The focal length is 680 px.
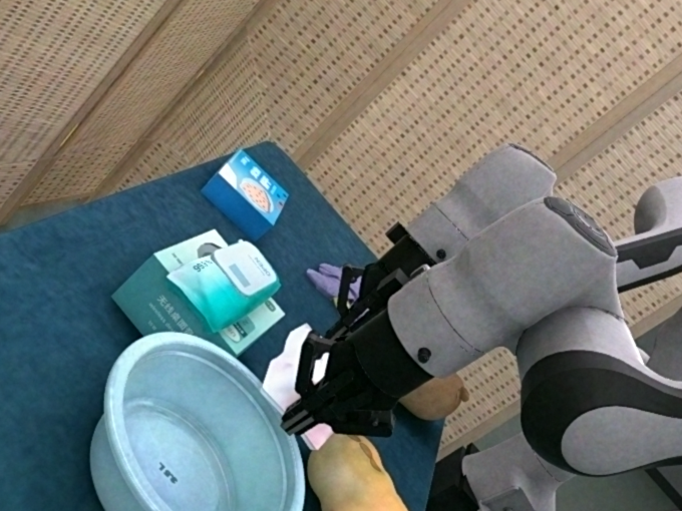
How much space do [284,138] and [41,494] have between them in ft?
4.967

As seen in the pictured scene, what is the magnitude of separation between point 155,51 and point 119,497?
126.7 cm

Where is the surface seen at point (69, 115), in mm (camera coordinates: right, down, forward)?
(-660, -340, 1625)

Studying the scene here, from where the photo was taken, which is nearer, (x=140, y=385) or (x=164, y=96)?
(x=140, y=385)

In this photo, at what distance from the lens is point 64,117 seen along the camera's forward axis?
5.313 ft

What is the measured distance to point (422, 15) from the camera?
72.03 inches

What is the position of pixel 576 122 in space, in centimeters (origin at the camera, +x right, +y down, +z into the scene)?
(64.0, -36.3, 185.5)

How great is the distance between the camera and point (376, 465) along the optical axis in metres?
0.897

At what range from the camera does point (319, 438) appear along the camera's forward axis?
27.87 inches

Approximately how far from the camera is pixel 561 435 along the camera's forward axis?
0.486 metres

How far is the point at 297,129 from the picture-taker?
200.6 cm

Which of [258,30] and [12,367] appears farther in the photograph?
[258,30]

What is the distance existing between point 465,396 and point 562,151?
0.936 m

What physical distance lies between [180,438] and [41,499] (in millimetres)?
194

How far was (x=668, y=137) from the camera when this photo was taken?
5.907 ft

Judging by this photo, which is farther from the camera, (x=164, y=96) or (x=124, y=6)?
(x=164, y=96)

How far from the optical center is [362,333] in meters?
0.613
